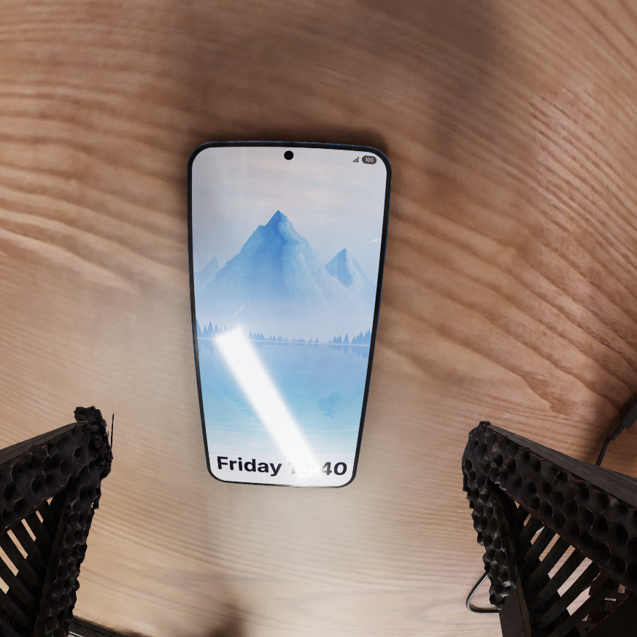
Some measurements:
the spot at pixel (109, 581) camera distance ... 23.0 centimeters
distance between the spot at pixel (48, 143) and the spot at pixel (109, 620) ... 41.1 centimeters
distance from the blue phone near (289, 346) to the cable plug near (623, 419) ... 22.2 centimeters
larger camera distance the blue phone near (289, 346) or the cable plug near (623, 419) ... the cable plug
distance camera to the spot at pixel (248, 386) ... 16.0 centimeters
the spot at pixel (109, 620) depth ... 26.0 centimeters
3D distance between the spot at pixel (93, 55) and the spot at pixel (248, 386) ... 15.8 centimeters
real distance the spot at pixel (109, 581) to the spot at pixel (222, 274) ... 28.1 centimeters
